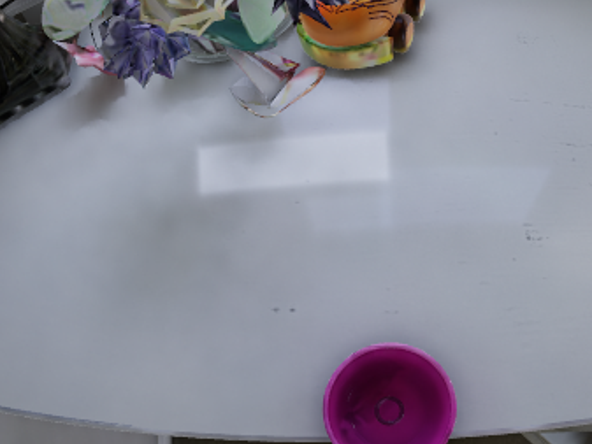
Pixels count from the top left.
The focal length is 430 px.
(1) How far off is the spot at (190, 25) from whoever took this picture? Report lengths in inches. Just the number.
Solution: 6.6
(2) Identify whichever of the pink container at (389, 422) and the yellow shade lamp at (28, 65) lies farther from the camera.
Solution: yellow shade lamp
(3) How far back from the spot at (524, 199) is the spot at (397, 51) along the optical axis? Report lengths in inches. Just the number.
Solution: 2.7
(4) The spot at (483, 337) closer than 4.2 in to the lens? Yes or no?
Solution: no
(5) How far off is the pink container at (389, 422) from the yellow shade lamp at (28, 65)? Report lengths in inches. Just the number.
Solution: 17.7
(6) Pick the nearer of the spot at (485, 393) and the spot at (215, 265).
Solution: spot at (485, 393)
